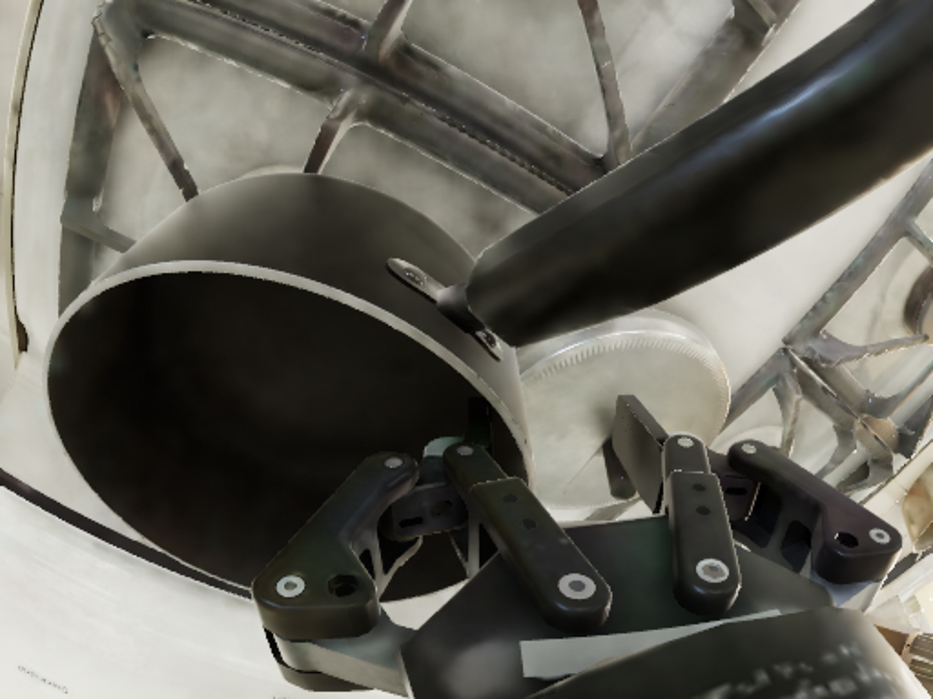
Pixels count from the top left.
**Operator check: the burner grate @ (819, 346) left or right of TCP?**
Right.

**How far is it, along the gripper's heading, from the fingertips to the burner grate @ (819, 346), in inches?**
Roughly 2.9 inches.

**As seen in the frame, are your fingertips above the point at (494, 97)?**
No.

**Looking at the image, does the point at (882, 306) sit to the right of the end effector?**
Yes.

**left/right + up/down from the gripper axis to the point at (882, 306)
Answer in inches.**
11.4 inches to the right / 1.0 inches up.

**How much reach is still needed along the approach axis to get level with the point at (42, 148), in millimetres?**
Roughly 34 millimetres.

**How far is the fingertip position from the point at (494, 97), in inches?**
Roughly 5.0 inches.

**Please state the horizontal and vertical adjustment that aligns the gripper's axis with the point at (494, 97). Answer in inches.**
0.8 inches to the left / 4.7 inches up.

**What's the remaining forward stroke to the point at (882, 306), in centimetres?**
Roughly 11.6 centimetres.

